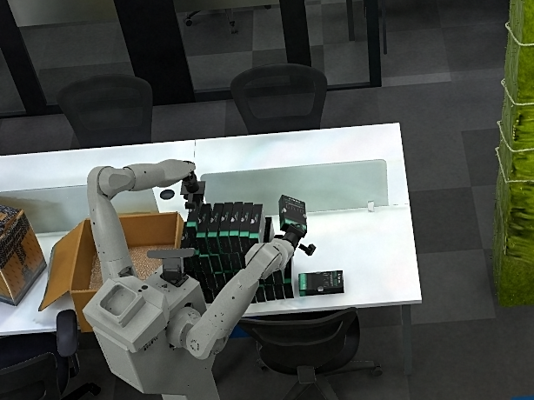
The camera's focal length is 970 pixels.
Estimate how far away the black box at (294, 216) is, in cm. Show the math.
True size ≈ 11.9 cm
Edge pixels: (279, 216), (307, 216)
Size in the image = 307 − 279 = 28 px
Depth = focal length × true size / size in the image = 970 × 11.9 / 28 = 412.2 cm
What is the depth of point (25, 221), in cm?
431.6
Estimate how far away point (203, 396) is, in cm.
398.3
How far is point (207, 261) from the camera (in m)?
4.13
